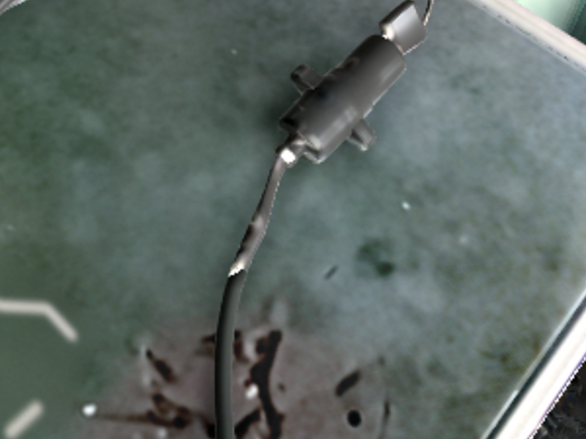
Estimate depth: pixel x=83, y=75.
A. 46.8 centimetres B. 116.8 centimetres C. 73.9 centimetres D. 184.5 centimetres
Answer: A.
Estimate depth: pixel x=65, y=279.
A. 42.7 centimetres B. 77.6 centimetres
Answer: A.
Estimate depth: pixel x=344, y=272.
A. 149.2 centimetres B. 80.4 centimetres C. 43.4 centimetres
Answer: C.
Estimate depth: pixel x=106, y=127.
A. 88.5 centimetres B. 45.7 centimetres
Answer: B.
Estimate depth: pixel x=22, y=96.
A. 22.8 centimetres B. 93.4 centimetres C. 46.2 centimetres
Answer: C.
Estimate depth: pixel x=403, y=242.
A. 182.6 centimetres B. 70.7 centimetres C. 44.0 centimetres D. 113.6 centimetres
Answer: C.
